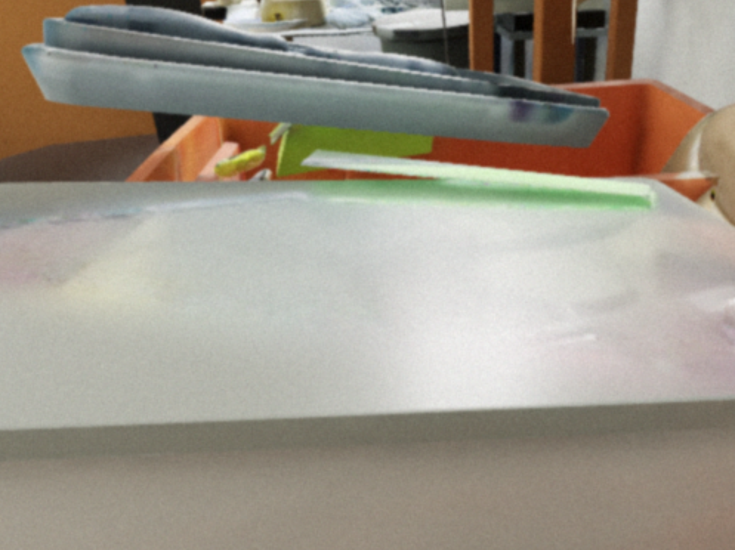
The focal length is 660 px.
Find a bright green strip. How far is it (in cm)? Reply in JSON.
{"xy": [537, 182], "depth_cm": 29.7}
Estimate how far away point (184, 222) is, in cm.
25.6
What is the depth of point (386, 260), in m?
0.23
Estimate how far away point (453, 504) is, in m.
0.19
